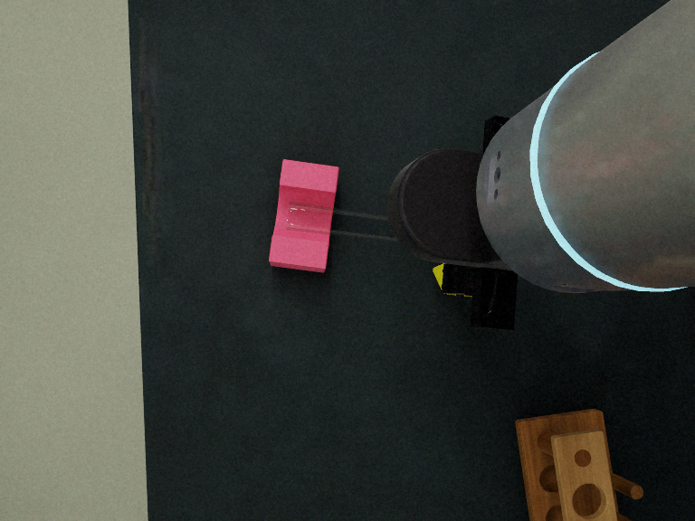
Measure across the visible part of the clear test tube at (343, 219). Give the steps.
Physical size: about 2.0 cm
Opposite edges: (341, 236), (345, 209)
Apparent size = sqrt((345 - 341)^2 + (236 - 209)^2) = 27 px
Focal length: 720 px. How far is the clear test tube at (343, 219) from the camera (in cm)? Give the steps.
Depth = focal length * physical size / apparent size = 720 * 2.0 / 27 = 53.3 cm
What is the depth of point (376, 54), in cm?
58.6
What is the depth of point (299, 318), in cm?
56.2
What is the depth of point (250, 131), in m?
0.574
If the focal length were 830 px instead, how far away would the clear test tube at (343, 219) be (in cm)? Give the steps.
Depth = focal length * physical size / apparent size = 830 * 2.0 / 27 = 61.5 cm
